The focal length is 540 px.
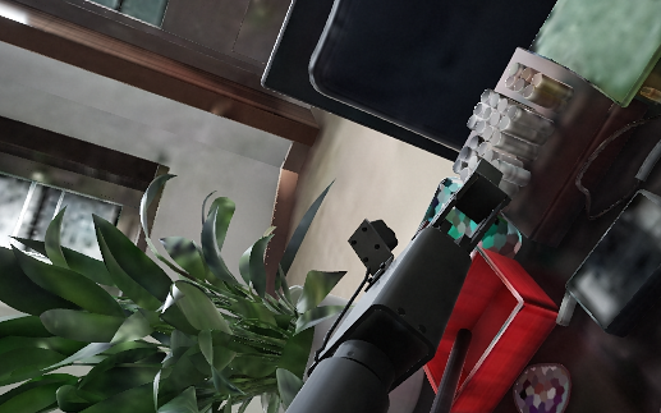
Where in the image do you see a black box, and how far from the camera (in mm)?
(634, 260), 422 mm

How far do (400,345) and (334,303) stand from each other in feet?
1.164

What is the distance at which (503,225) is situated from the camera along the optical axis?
1.806 feet

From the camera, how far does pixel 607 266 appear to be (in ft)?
1.451

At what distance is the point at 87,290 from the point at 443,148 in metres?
0.820

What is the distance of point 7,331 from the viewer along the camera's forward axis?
51.3cm

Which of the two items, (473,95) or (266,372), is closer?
(266,372)

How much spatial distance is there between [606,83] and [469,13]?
0.528m

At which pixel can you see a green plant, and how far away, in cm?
[1,347], 50.4 cm

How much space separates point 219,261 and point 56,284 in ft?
0.551

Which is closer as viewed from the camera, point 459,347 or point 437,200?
point 459,347

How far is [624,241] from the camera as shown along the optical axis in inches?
17.12

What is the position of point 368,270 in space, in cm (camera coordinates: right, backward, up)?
(2.8, -39.2, -4.6)

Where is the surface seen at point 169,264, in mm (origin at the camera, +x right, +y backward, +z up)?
(-186, -621, -66)

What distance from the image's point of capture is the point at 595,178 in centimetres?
49.7

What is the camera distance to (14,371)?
0.503m

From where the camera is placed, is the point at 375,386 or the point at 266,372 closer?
the point at 375,386

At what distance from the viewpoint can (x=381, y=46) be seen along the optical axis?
95.9 centimetres

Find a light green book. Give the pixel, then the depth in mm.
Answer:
(606,8), 494 mm

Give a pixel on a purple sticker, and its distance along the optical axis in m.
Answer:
(540, 394), 0.492 m

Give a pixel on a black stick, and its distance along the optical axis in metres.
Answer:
(444, 390), 0.509 metres

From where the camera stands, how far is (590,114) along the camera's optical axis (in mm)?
488
